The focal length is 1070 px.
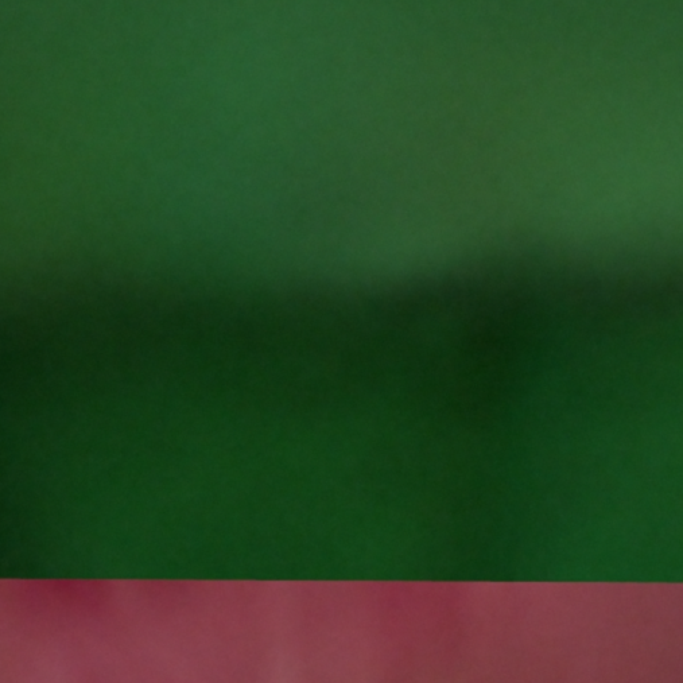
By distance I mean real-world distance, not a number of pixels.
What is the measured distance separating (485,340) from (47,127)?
1.006 meters

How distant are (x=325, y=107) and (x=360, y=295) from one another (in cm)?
41.6

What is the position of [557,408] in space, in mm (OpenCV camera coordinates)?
(479, 149, 2423)

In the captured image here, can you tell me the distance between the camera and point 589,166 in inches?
83.78

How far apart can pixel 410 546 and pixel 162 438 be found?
661 mm

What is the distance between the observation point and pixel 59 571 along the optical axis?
257.3 centimetres

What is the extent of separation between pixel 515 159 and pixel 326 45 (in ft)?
1.436

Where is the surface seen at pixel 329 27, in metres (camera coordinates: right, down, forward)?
(-0.022, -0.575, 1.949)

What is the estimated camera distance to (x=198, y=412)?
2.364 m

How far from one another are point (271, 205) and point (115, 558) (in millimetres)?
989

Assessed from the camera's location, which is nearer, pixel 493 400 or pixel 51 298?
pixel 51 298

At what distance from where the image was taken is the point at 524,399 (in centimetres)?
240.4

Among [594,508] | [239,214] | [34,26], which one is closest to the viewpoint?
[34,26]

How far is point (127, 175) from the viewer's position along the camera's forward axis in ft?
6.786

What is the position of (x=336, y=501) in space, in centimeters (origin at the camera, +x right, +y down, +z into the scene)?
(-1.3, 37.3, 251.8)

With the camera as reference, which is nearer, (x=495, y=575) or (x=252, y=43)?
(x=252, y=43)

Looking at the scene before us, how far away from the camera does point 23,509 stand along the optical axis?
2.470 m

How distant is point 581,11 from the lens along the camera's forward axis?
196.9 cm

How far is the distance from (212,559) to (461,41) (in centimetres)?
134.6

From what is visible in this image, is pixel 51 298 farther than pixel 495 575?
No

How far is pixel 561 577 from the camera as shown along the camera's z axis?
2.684 metres

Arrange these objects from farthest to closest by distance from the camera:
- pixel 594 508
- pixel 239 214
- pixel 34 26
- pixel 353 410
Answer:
pixel 594 508 > pixel 353 410 > pixel 239 214 > pixel 34 26

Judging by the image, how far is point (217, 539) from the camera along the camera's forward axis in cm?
255.3
